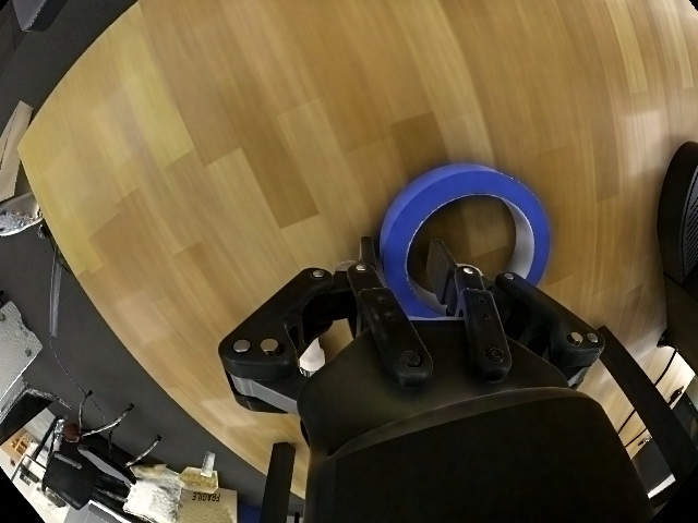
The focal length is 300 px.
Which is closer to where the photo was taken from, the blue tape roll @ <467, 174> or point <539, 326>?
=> Point <539, 326>
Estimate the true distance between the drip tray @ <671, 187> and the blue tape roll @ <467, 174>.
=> 20.5 cm
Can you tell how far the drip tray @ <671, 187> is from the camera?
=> 13.1 cm
